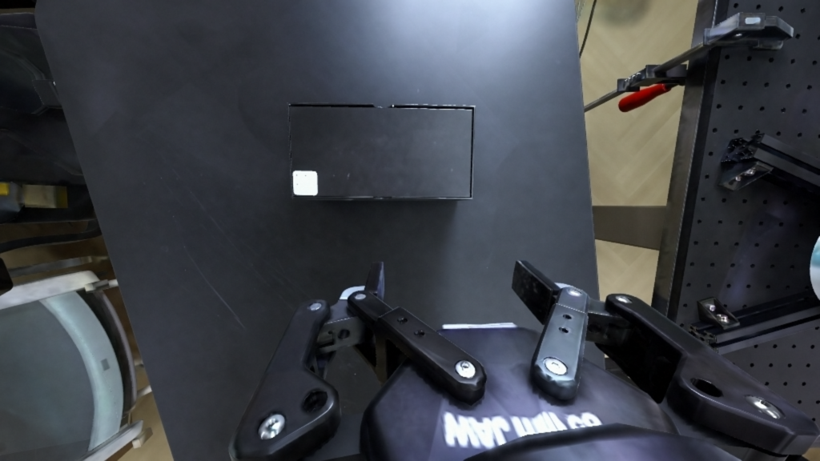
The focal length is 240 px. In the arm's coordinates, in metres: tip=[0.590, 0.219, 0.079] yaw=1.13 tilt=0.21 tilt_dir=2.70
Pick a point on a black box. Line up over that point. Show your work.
Black box: at (387, 164)
Going straight down, the gripper lands at: (423, 234)
Offset right in the picture ≈ -0.045 m
Offset up in the picture ≈ 0.087 m
Picture right, in the arm's axes = (cos(yaw), sin(yaw)) = (cos(1.13), sin(1.13)) = (0.427, 0.904)
Picture up, in the arm's axes = (-sin(yaw), cos(yaw)) = (-0.904, 0.427)
Move = offset right × picture right + offset up × picture up = -0.045 × (0.427, 0.904) + 0.087 × (-0.904, 0.427) = (-0.098, -0.004) m
New position = tip + move = (0.590, 0.219) + (-0.098, -0.004) = (0.492, 0.215) m
Length of the move = √((-0.098)² + (-0.004)²) = 0.098 m
Lined up before moving (within 0.02 m)? 0.098 ≥ 0.02, so no
